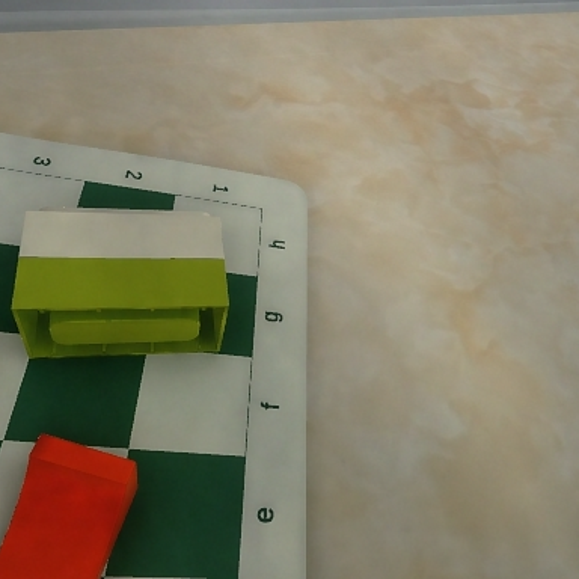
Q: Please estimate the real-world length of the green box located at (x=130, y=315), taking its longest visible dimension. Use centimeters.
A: The physical length of the green box located at (x=130, y=315) comes to roughly 6.5 centimetres.
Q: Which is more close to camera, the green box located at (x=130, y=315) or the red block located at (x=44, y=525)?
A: Between the green box located at (x=130, y=315) and the red block located at (x=44, y=525), the one more in the foreground is the red block.
